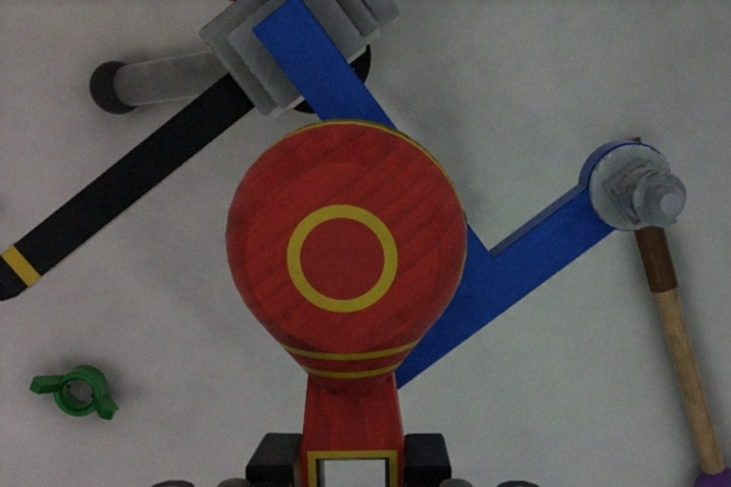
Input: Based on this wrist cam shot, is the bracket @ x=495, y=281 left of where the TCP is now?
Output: Nope
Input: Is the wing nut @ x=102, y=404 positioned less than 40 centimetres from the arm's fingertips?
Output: Yep
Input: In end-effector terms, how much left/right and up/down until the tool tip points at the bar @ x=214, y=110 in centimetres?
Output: Left by 3.6 centimetres / up by 7.0 centimetres
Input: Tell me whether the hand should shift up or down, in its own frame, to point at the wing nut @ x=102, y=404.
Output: Down
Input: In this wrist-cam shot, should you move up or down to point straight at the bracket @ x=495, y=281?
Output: Up
